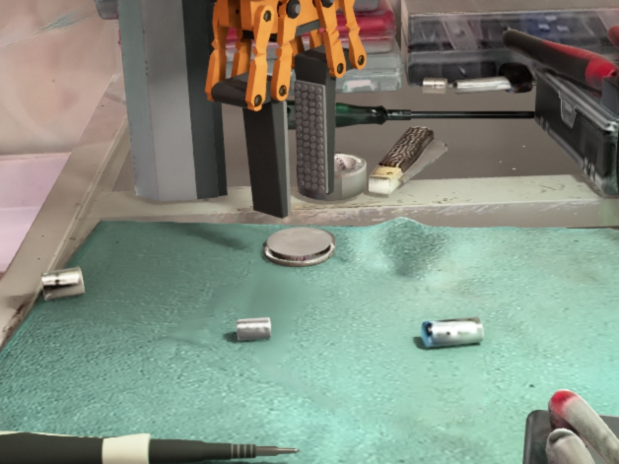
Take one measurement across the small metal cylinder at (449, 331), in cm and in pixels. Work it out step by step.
True span ≈ 2.8 cm
Opposite edges: (421, 334), (482, 329)
Apparent span = √((482 − 421)² + (334 − 329)²) = 61 px
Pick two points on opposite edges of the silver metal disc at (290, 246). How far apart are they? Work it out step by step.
True span ≈ 4.0 cm
Opposite edges: (264, 246), (335, 246)
Apparent span = 335 − 264 = 71 px
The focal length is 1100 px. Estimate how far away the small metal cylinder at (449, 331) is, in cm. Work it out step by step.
Distance = focal length × true span ÷ apparent span = 1100 × 2.8 ÷ 61 = 50.5 cm
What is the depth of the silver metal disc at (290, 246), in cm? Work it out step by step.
Distance = focal length × true span ÷ apparent span = 1100 × 4.0 ÷ 71 = 62.0 cm
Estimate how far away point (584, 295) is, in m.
0.551
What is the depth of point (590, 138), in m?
0.695
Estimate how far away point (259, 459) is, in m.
0.435
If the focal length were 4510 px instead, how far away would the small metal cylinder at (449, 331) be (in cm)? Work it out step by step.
Distance = focal length × true span ÷ apparent span = 4510 × 2.8 ÷ 61 = 207.0 cm
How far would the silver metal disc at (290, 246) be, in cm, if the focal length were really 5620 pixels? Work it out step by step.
Distance = focal length × true span ÷ apparent span = 5620 × 4.0 ÷ 71 = 316.6 cm
